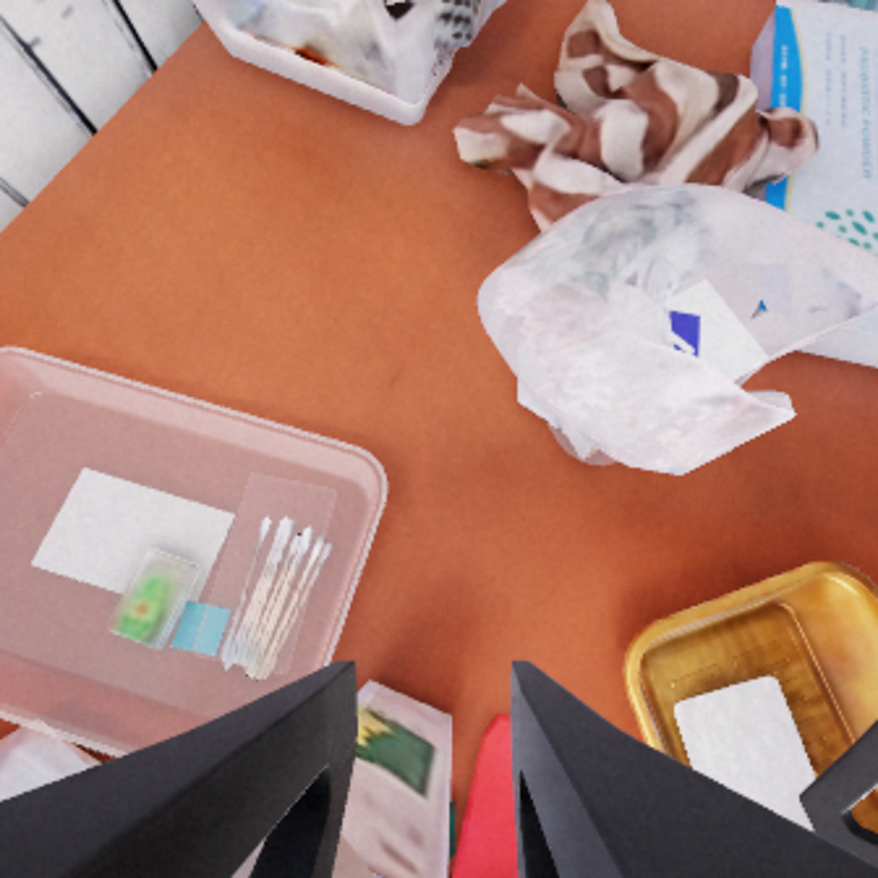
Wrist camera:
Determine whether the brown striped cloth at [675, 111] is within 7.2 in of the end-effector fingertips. no
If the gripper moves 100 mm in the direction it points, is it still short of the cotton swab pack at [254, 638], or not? yes
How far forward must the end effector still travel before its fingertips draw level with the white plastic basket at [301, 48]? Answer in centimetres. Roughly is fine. The forward distance from the fingertips along the tool axis to the white plastic basket at [301, 48] is 32 cm.
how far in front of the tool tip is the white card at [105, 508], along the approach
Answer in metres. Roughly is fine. Looking down the gripper's axis, the fingertips are behind the white card at [105, 508] by 0.22 m.
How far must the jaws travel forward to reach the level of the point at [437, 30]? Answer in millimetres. The forward distance from the fingertips along the tool axis to the point at [437, 30] is 294 mm.
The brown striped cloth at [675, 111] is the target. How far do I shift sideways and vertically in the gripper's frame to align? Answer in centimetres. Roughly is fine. Aligning the claw with the brown striped cloth at [675, 111] in gripper coordinates takes 13 cm to the right and 21 cm up.
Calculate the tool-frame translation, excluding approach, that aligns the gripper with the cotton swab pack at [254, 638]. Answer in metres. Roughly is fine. The sideways and vertical offset from the gripper's axis to the cotton swab pack at [254, 638] is 0.11 m to the left and 0.10 m down.
